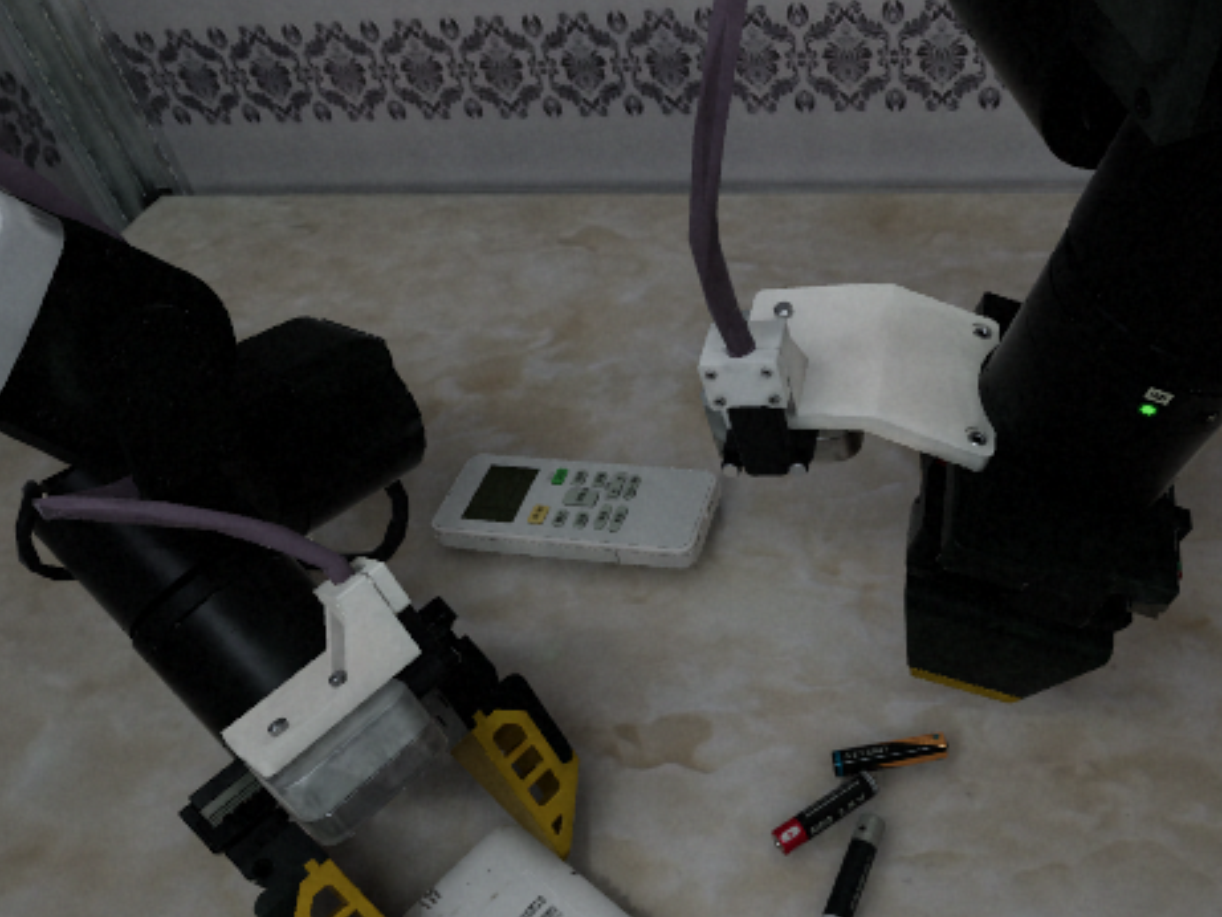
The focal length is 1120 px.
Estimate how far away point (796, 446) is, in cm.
28.7
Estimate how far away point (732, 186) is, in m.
0.79
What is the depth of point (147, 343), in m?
0.32
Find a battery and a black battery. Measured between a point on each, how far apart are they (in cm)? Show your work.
Battery: at (873, 759), depth ≈ 41.7 cm
Black battery: at (862, 788), depth ≈ 40.9 cm
Offset in the image plane ≈ 1.0 cm
Depth offset = 41.7 - 40.9 = 0.8 cm
Total distance = sqrt(offset in the image plane^2 + depth offset^2) = sqrt(1.0^2 + 0.8^2) = 1.3 cm
